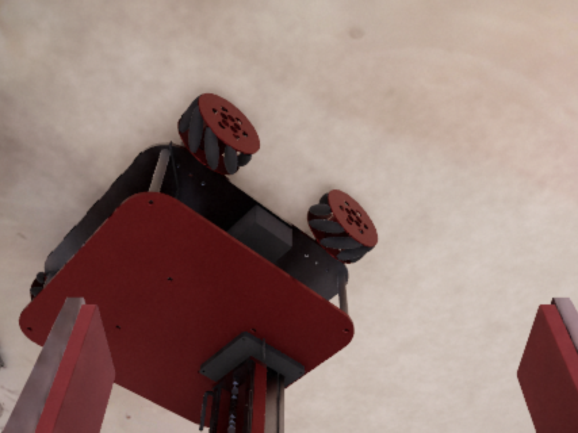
Camera distance of point 274,240? A rough figure will do.
1.4 m

Point 87,100: less than 3.4 m from camera? Return a boolean.
True

point 427,313 vs point 150,292, which is further away
Point 427,313

Of point 481,245 and point 238,61, which has the smaller depth?
Point 238,61

What's the range from the camera to point 168,180? A rough figure will do.
1.4 m

